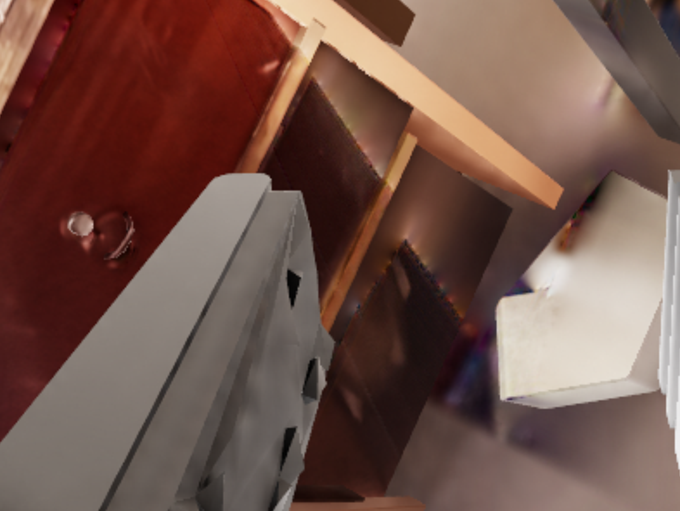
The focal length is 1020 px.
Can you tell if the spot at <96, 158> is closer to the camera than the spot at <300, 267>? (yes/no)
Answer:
No.
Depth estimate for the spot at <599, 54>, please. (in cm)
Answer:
92.9 cm.
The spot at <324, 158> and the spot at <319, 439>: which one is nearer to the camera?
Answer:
The spot at <324, 158>.
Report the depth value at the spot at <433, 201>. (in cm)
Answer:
104.4 cm.
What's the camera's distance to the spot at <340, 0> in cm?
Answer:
125.2 cm.
